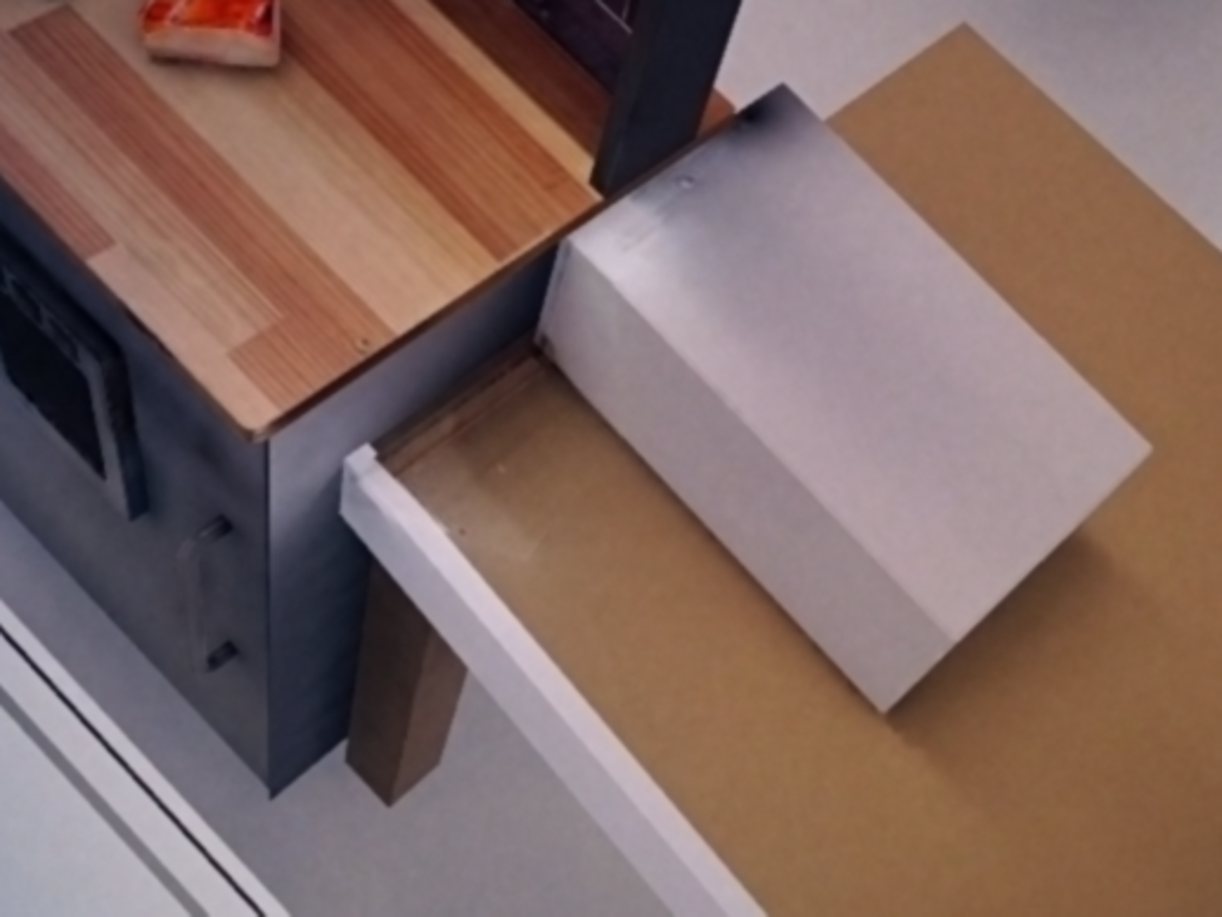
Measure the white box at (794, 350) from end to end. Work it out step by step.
Physical size ≈ 26.5 cm
Endpoints: (637, 188), (1020, 582)
Apparent size = sqrt((1020 - 637)^2 + (582 - 188)^2) = 549 px
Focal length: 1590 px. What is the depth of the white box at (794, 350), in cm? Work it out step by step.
Depth = focal length * physical size / apparent size = 1590 * 26.5 / 549 = 76.7 cm
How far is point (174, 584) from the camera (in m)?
0.963
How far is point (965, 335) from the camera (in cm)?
79.6
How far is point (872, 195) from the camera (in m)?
0.822
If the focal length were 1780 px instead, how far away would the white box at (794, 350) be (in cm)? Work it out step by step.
Depth = focal length * physical size / apparent size = 1780 * 26.5 / 549 = 85.9 cm
